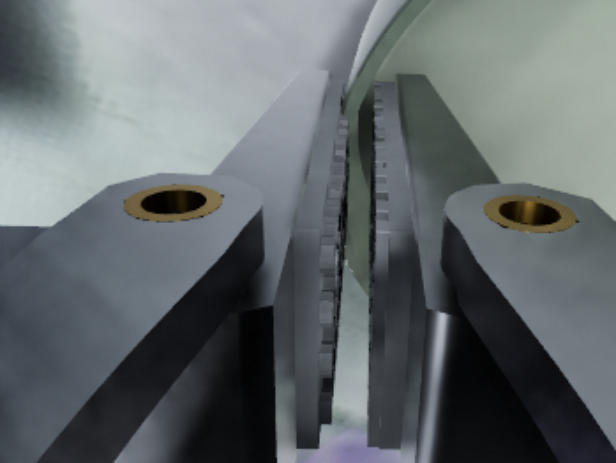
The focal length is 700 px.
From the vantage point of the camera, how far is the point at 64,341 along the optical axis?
0.104 feet

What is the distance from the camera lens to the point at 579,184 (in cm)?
11.9

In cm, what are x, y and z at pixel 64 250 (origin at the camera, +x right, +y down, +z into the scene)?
(-1.3, 0.1, 4.0)

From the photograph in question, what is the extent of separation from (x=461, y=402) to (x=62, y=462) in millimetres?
25

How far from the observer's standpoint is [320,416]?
0.063 metres

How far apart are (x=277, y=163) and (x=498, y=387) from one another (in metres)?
0.031

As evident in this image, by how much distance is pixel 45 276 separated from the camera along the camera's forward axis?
0.037m

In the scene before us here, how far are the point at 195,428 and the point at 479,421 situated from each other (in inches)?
0.72

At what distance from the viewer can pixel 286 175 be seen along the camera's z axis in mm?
63

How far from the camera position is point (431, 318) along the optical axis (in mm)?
42

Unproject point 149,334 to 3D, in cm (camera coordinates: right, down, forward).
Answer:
(-0.7, 0.5, 3.2)

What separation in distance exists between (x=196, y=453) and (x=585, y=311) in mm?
27

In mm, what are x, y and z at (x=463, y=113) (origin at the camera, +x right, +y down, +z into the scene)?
(26, -19, 111)

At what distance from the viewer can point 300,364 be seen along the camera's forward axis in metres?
0.059

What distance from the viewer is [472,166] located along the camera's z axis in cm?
6.5

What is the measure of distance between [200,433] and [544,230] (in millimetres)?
25

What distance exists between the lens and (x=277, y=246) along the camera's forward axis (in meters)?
0.050
